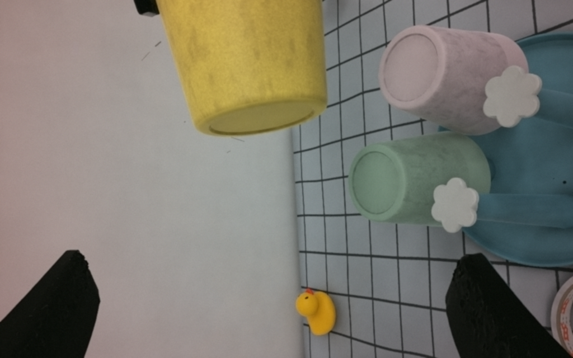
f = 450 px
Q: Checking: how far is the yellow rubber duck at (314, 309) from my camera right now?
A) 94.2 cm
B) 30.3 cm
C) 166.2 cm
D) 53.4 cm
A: D)
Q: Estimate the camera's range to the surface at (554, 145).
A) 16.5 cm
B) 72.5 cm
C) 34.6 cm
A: C)
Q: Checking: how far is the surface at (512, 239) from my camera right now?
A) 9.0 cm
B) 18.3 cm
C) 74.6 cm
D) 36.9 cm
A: D)
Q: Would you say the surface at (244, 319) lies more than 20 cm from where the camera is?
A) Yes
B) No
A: A)
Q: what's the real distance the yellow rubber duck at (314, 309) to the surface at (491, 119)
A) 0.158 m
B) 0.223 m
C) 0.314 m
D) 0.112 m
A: C)
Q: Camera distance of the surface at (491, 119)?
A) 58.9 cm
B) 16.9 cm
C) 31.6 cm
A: C)
